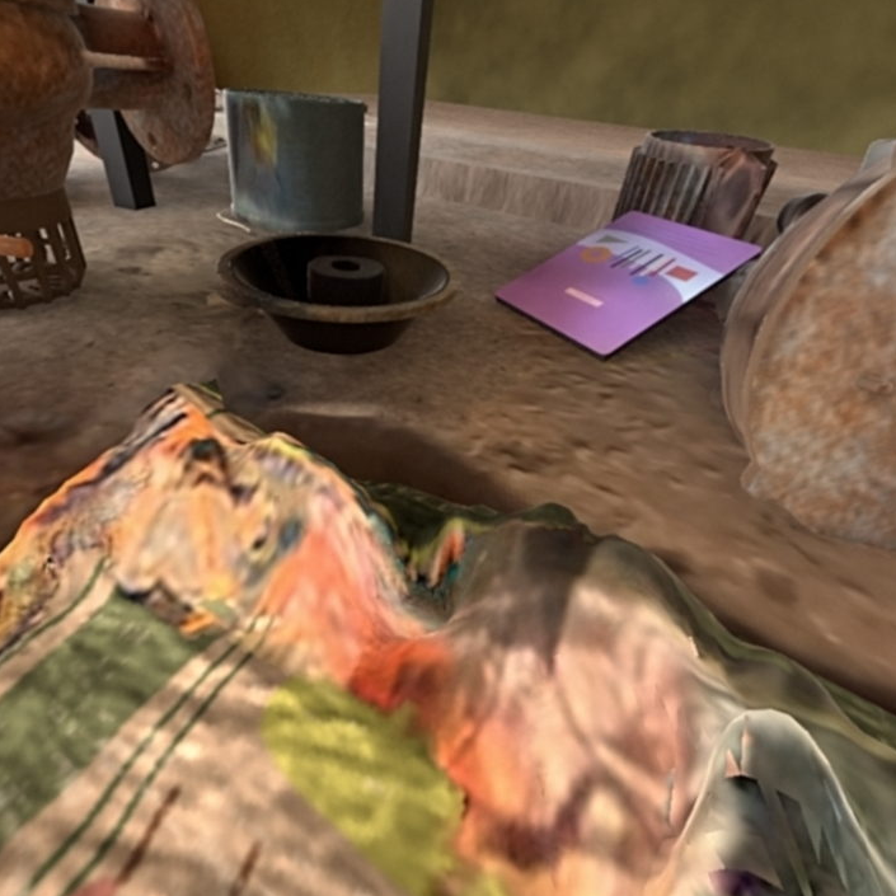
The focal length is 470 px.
From where the camera stands, is the grey-green slatted cylinder at pixel (291, 174) or the dark round cover at pixel (333, 280) closer?
Answer: The dark round cover
If I'm looking through this camera, how far away is the purple book at pixel (606, 300)? Give it in cm.
Answer: 51cm
Planning a pinch grasp on the grey-green slatted cylinder at pixel (291, 174): how wide is it? Give it in cm.
Answer: 21cm
how far is the dark round cover at pixel (333, 280) from the grey-green slatted cylinder at pixel (291, 174) in real life
Give it in cm.
Answer: 35cm
